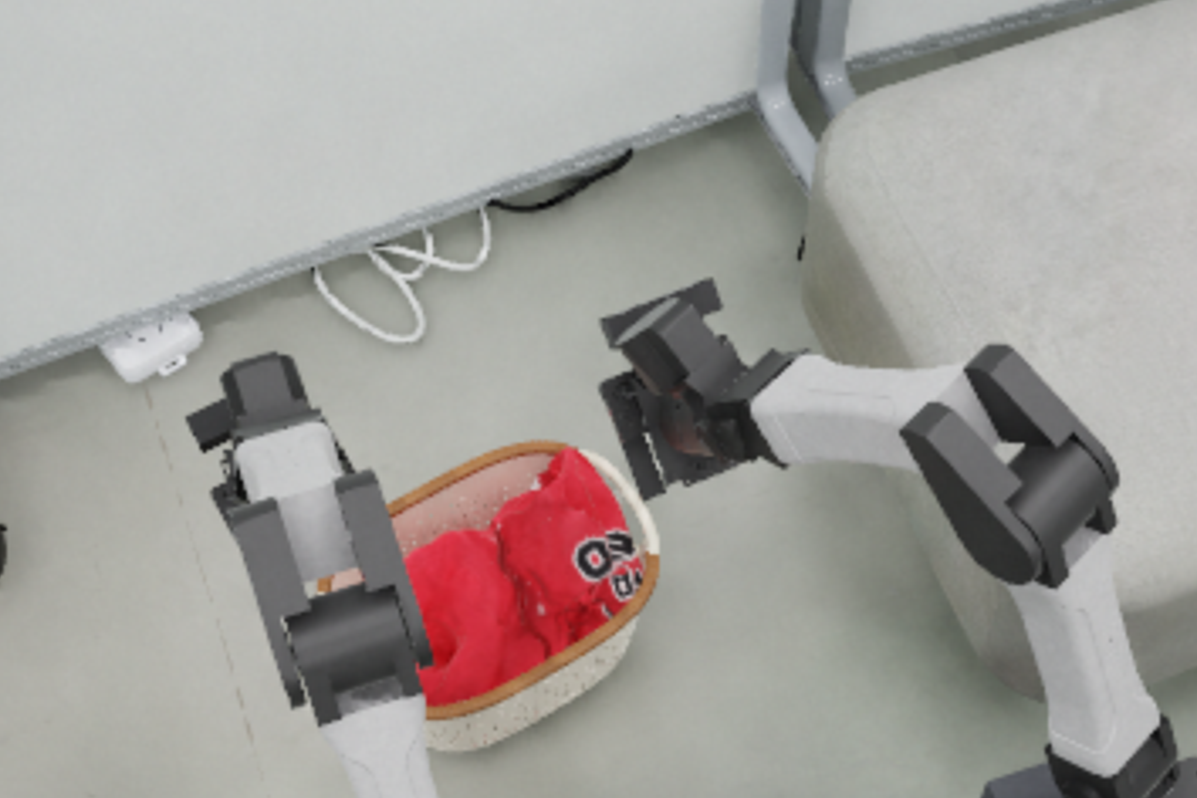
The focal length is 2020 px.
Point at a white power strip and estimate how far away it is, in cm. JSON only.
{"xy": [167, 343], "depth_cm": 210.6}
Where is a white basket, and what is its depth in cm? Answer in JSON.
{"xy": [471, 718], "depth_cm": 185.1}
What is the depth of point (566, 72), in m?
2.076
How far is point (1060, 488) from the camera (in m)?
1.251
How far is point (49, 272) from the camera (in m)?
1.962
